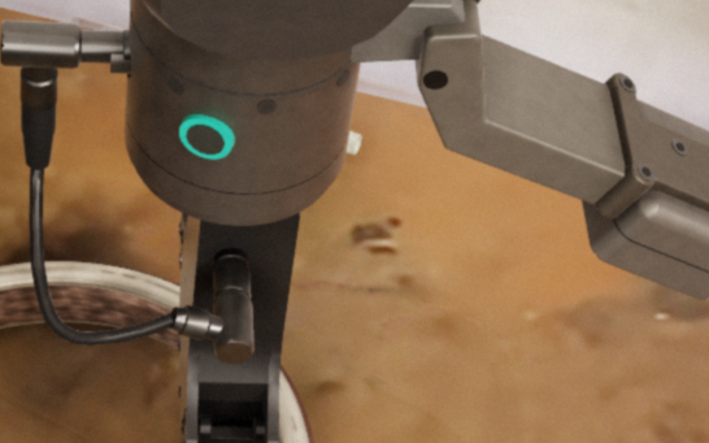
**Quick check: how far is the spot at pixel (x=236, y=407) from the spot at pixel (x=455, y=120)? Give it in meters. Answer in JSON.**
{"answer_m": 0.125}

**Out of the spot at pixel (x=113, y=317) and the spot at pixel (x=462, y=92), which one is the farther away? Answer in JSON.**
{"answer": "spot at pixel (x=113, y=317)"}

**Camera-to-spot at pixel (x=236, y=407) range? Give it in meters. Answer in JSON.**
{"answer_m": 0.648}

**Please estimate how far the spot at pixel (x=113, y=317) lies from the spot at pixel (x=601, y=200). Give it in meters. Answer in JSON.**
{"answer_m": 0.217}

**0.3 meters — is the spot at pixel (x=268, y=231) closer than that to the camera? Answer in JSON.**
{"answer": false}

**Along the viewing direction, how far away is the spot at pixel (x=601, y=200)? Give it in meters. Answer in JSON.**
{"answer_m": 0.592}

